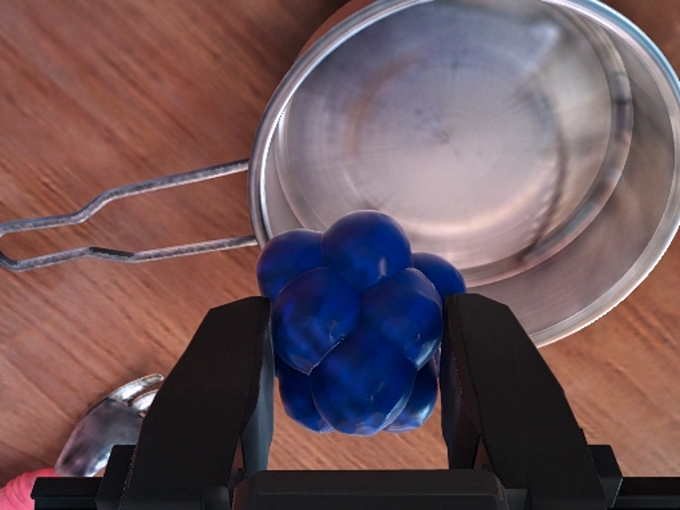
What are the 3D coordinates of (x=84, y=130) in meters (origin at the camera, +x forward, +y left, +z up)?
(0.202, 0.065, 0.032)

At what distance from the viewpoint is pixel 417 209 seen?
0.697ft

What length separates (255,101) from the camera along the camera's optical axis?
7.77 inches

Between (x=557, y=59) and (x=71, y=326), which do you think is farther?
(x=71, y=326)

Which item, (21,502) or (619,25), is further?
(21,502)

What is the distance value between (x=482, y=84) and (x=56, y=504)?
0.13 metres

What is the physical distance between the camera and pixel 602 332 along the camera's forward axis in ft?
0.79

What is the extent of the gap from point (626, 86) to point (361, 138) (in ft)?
0.21

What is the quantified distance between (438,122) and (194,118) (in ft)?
0.20

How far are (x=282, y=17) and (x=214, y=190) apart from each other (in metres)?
0.05

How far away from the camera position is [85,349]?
0.24 metres

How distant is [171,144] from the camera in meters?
0.20

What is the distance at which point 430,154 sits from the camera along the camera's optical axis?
203 mm

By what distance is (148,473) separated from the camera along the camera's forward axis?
0.364 ft

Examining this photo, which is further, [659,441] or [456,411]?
[659,441]

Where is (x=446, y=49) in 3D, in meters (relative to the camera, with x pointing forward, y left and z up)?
(0.187, -0.025, 0.048)

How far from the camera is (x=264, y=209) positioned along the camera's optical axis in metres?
0.18
